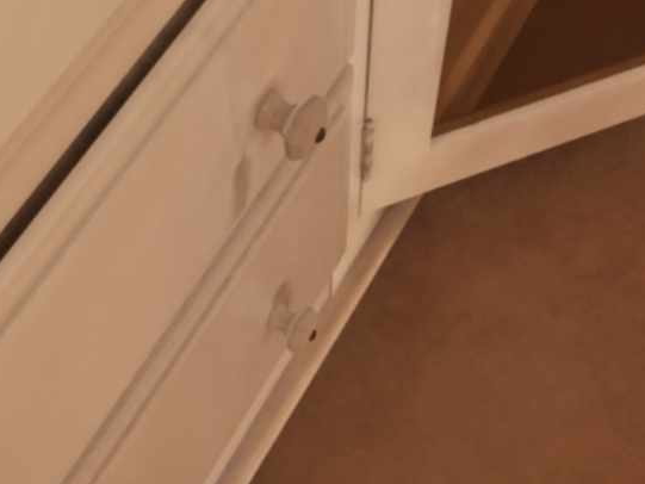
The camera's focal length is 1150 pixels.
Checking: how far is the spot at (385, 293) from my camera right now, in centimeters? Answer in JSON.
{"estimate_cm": 107.1}

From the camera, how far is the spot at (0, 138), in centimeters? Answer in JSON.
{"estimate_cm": 38.0}

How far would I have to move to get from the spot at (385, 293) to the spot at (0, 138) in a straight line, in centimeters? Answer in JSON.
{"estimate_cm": 71.4}

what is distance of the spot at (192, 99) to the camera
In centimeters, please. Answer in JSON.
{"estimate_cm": 49.8}

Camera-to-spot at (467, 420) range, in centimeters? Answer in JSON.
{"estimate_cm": 101.8}

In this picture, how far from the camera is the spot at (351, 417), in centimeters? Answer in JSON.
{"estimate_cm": 101.8}

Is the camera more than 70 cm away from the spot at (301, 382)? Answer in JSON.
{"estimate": true}

